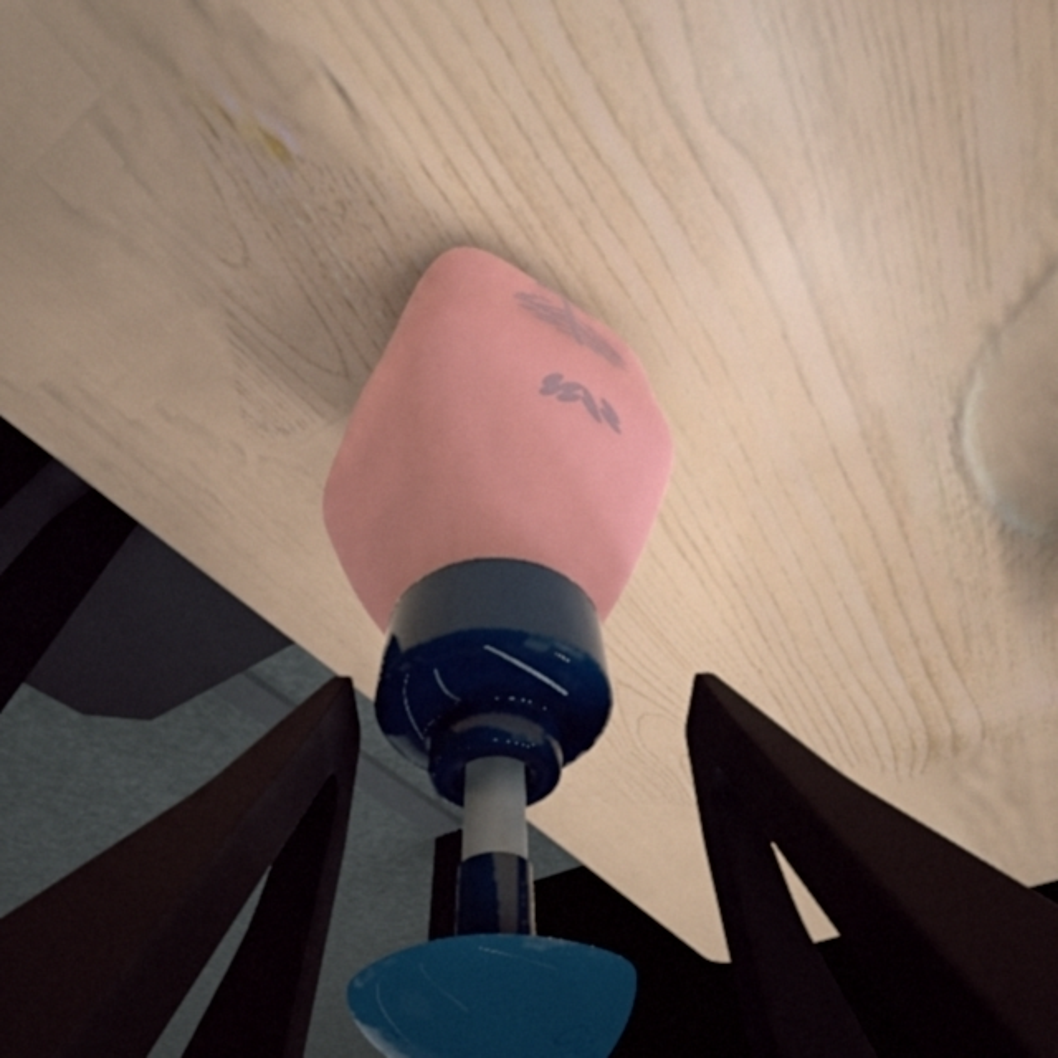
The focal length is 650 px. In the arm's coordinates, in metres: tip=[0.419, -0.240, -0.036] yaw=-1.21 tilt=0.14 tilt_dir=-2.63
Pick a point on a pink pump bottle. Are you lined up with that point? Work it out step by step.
Pink pump bottle: pixel (485, 471)
Spot straight below the gripper: (522, 654)
Gap right in the picture ≈ -0.006 m
Gap up in the picture ≈ 0.030 m
Picture right, in the arm's axes = (cos(yaw), sin(yaw)) = (cos(-1.21), sin(-1.21)) = (0.353, -0.936)
Picture up, in the arm's axes = (-sin(yaw), cos(yaw)) = (0.936, 0.353)
Move = gap right × picture right + gap up × picture up = -0.006 × (0.353, -0.936) + 0.030 × (0.936, 0.353) = (0.026, 0.016) m
Target = tip + move = (0.419, -0.240) + (0.026, 0.016) = (0.445, -0.224) m
Distance to move = √(0.026² + 0.016²) = 0.031 m
Lined up (within 0.02 m)? 0.031 ≥ 0.02, so no
